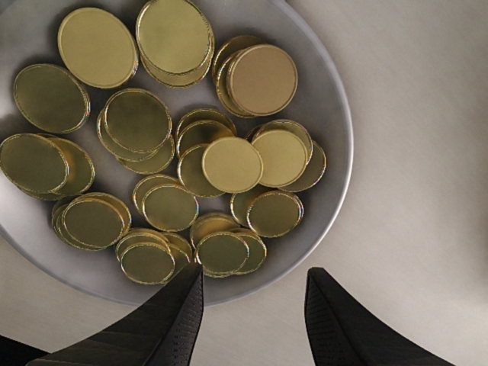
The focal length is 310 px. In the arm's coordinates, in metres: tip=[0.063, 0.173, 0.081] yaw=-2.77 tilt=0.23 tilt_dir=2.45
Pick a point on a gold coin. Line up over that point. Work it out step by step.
Gold coin: at (230, 165)
Where the gripper would land: (242, 195)
Error right in the image ≈ -0.007 m
Error up in the image ≈ 0.023 m
Image right, in the arm's axes = (cos(yaw), sin(yaw)) = (cos(-2.77), sin(-2.77)) = (-0.932, -0.363)
Image up, in the arm's axes = (-sin(yaw), cos(yaw)) = (0.363, -0.932)
Move = error right · image right + error up · image up = -0.007 · (-0.932, -0.363) + 0.023 · (0.363, -0.932) = (0.015, -0.019) m
Goal = tip + move = (0.063, 0.173) + (0.015, -0.019) = (0.078, 0.154) m
Length of the move = √(0.015² + (-0.019)²) = 0.024 m
Lined up before moving (within 0.02 m)? 0.024 ≥ 0.02, so no
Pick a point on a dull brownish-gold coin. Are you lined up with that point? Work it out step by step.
Dull brownish-gold coin: at (255, 90)
Where the gripper would land: (242, 195)
Error right in the image ≈ 0.006 m
Error up in the image ≈ 0.062 m
Image right, in the arm's axes = (cos(yaw), sin(yaw)) = (cos(-2.77), sin(-2.77)) = (-0.932, -0.363)
Image up, in the arm's axes = (-sin(yaw), cos(yaw)) = (0.363, -0.932)
Move = error right · image right + error up · image up = 0.006 · (-0.932, -0.363) + 0.062 · (0.363, -0.932) = (0.017, -0.060) m
Goal = tip + move = (0.063, 0.173) + (0.017, -0.060) = (0.080, 0.113) m
Length of the move = √(0.017² + (-0.060)²) = 0.062 m
Lined up (within 0.02 m)? 0.062 ≥ 0.02, so no
